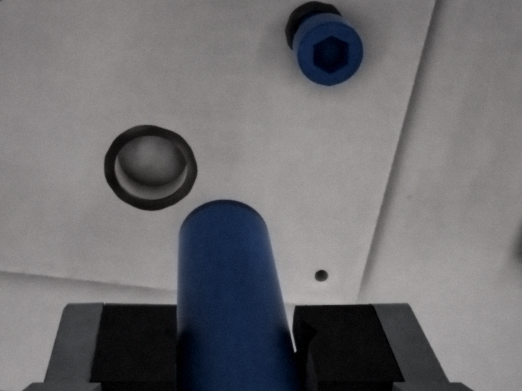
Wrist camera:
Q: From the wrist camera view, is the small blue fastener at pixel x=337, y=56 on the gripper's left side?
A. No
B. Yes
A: A
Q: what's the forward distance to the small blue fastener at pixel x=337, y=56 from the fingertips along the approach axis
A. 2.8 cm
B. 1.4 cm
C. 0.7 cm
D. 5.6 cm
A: D
